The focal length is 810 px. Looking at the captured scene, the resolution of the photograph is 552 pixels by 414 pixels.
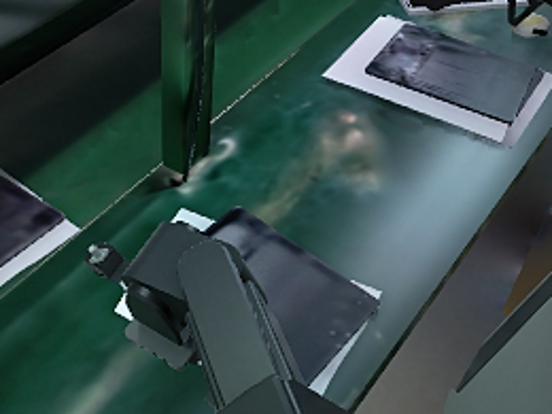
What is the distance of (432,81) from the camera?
1225 mm

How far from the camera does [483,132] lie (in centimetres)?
115.5

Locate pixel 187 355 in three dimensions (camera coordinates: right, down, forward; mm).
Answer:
(-79, 133, 716)

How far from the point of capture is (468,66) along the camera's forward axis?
1261 millimetres

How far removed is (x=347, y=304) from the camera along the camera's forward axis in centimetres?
91.2

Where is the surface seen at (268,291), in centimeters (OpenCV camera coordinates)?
(-0.9, 9.6, 91.6)

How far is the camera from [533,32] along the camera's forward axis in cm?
133.2

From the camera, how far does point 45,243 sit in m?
0.957

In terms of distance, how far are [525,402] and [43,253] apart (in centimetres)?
66.1

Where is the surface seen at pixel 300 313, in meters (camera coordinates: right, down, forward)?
(0.027, 0.118, 0.897)

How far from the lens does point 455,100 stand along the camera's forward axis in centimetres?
119.5

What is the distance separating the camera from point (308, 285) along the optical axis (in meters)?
0.928

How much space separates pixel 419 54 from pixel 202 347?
83.1 cm

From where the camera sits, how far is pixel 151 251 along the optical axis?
0.648 metres
